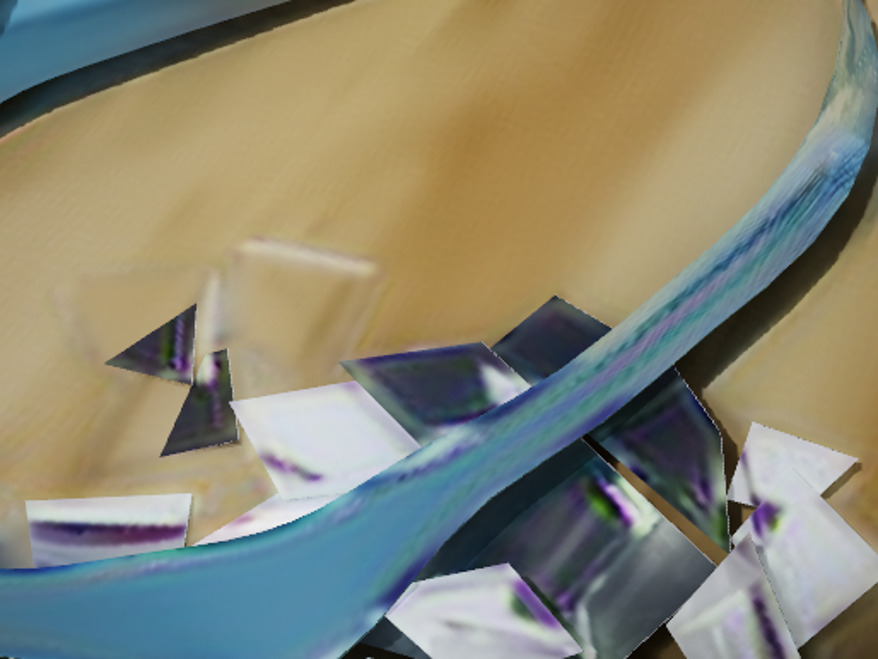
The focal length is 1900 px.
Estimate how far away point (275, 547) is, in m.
0.31
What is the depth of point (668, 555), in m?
0.31
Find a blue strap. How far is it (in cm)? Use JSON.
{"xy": [202, 589], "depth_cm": 30.9}
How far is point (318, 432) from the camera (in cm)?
33.9
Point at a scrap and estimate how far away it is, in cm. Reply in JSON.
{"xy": [749, 610], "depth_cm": 30.4}
